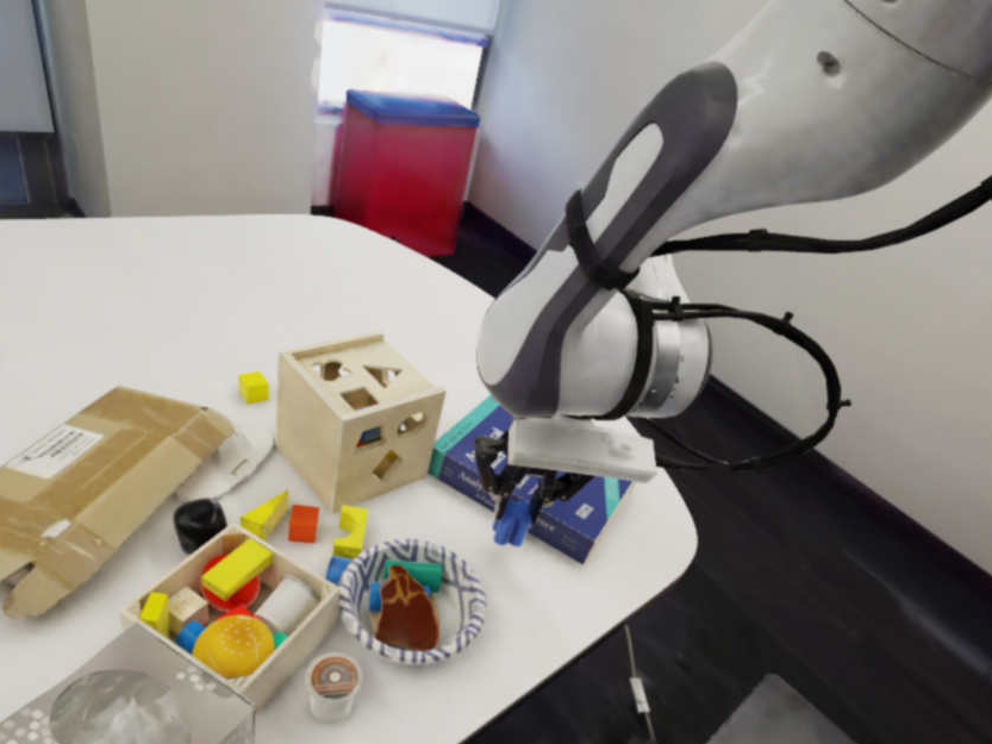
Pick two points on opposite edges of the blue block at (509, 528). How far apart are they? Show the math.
True span: about 5.4 cm
Edges: (503, 545), (521, 501)
Span in the image = sqrt((521 - 503)^2 + (545 - 501)^2) = 48 px
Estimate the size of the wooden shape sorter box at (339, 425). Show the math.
True span: about 22.2 cm
Edges: (275, 439), (444, 403)
Span in the image = sqrt((444 - 275)^2 + (439 - 403)^2) = 173 px
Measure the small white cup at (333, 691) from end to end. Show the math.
True span: about 6.1 cm
Edges: (333, 652), (333, 723)
Span in the image = 723 - 652 = 71 px
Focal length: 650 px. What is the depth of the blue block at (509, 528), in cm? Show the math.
Depth = focal length * true span / span in the image = 650 * 5.4 / 48 = 73.1 cm
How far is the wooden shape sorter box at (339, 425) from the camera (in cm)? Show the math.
Depth = focal length * true span / span in the image = 650 * 22.2 / 173 = 83.4 cm
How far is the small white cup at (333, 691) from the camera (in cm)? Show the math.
Depth = focal length * true span / span in the image = 650 * 6.1 / 71 = 55.8 cm
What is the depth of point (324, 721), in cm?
57.4
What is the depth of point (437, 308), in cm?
120.6
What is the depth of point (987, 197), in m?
0.299
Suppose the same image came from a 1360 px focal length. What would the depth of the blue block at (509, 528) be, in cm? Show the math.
Depth = focal length * true span / span in the image = 1360 * 5.4 / 48 = 153.0 cm
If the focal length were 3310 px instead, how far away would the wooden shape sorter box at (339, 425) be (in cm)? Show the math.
Depth = focal length * true span / span in the image = 3310 * 22.2 / 173 = 424.8 cm
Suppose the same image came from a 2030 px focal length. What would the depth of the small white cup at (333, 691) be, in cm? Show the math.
Depth = focal length * true span / span in the image = 2030 * 6.1 / 71 = 174.4 cm
